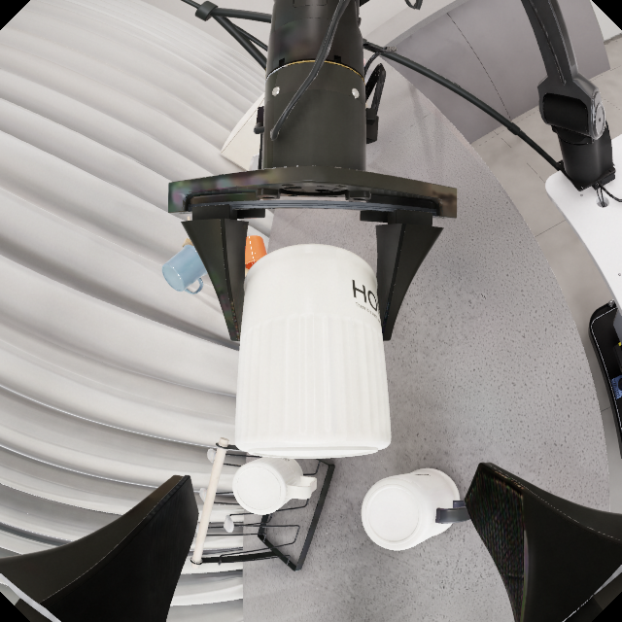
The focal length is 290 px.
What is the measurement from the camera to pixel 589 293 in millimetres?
753

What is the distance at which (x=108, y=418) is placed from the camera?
43.4 centimetres

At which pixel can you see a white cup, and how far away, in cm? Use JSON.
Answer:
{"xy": [311, 347], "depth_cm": 11.6}

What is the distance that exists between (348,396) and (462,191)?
0.47m

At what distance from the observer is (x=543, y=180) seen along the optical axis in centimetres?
101.3

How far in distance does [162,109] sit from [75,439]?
1.11 metres

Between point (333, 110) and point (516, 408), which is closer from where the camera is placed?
point (333, 110)

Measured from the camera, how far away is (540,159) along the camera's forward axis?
103.9 centimetres

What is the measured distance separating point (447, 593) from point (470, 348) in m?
0.33

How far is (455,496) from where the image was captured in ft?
0.85

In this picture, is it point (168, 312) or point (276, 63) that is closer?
point (276, 63)

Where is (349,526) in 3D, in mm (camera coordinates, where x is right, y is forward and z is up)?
(58, 349, -325)

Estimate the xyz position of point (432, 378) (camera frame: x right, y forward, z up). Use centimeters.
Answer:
(16.5, 35.9, -9.1)

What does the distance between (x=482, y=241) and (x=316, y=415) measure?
393 mm

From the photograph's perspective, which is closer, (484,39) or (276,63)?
(276,63)

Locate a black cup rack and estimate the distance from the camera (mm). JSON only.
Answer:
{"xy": [213, 458], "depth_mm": 404}

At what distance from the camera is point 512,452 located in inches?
9.48

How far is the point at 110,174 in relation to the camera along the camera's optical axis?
1.964 ft

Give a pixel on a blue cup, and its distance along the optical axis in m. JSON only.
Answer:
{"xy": [182, 275], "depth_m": 0.490}

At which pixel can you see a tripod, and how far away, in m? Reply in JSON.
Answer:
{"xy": [214, 10], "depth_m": 0.491}

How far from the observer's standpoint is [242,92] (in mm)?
1234
